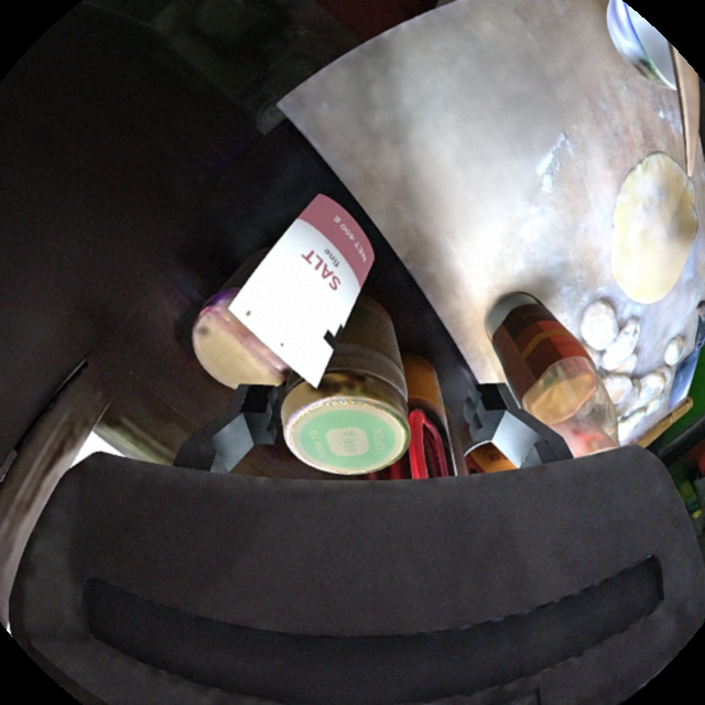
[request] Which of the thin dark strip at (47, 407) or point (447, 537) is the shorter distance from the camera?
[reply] point (447, 537)
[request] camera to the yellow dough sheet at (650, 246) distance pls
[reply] 0.222 m
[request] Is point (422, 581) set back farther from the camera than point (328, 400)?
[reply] no
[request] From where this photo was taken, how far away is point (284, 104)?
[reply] 0.178 m
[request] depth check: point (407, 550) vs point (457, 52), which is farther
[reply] point (457, 52)
